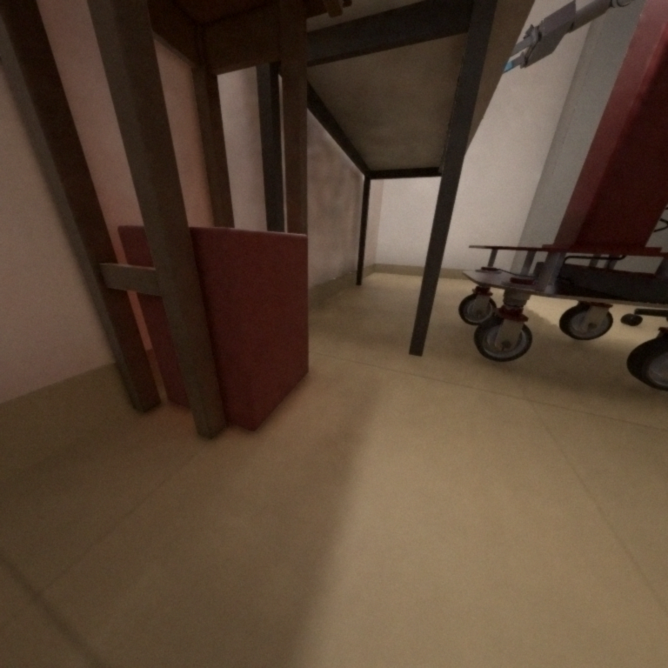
range pixel (461, 152) to the dark red crate @ (259, 289) - 21.5 in
proximity winner pixel (377, 218) vs pixel (127, 250) - pixel (127, 250)
the dark red crate @ (259, 289) vs pixel (634, 404) farther - pixel (634, 404)
pixel (90, 210) range from camera - 12.4 in
pixel (634, 404) to pixel (382, 644) straight line - 29.0 in
distant one of pixel (458, 17), pixel (382, 644) - pixel (458, 17)
pixel (461, 152) depth (from camera) - 19.8 in
